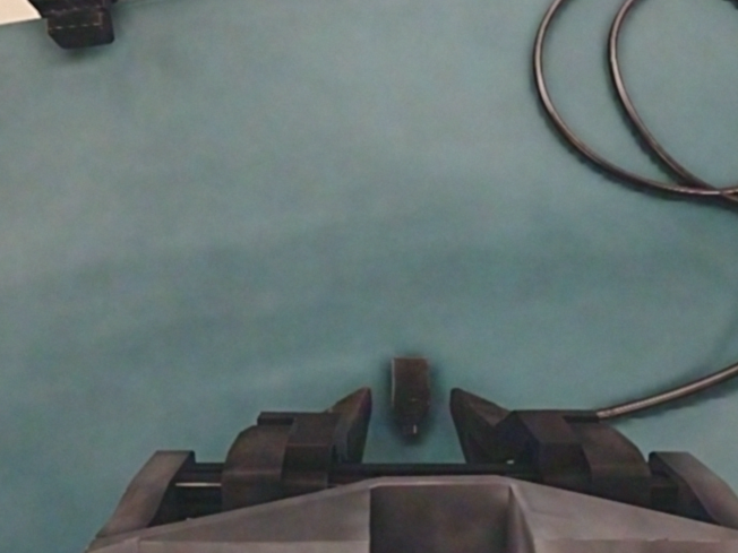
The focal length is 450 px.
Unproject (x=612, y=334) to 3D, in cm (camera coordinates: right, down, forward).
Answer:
(12.5, 2.9, 23.0)

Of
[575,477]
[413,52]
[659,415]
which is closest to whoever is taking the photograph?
[575,477]

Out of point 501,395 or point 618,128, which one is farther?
point 618,128

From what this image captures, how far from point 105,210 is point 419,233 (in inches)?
6.77

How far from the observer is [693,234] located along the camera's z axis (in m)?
0.243

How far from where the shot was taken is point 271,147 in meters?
0.259

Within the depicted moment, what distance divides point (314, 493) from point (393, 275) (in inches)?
5.95

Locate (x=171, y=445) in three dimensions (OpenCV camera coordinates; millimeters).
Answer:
(-93, 80, 219)

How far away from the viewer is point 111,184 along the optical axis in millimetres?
254

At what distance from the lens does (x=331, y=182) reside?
25.3 cm

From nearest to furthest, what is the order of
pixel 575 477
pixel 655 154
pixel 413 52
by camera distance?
1. pixel 575 477
2. pixel 655 154
3. pixel 413 52

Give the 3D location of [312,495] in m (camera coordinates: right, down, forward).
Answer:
(-0.012, 0.046, 0.097)

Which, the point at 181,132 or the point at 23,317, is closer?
the point at 23,317

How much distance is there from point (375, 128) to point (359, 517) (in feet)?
0.719

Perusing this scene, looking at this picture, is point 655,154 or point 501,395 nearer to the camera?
point 501,395

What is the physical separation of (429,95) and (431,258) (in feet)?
0.334

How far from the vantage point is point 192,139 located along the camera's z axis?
0.261 metres

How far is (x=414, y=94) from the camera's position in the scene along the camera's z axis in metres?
0.267

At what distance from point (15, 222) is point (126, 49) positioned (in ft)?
0.396

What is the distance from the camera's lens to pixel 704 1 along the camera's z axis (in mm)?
283

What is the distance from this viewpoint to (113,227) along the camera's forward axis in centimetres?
24.7

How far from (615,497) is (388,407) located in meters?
0.121

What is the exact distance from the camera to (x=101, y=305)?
23.6 centimetres
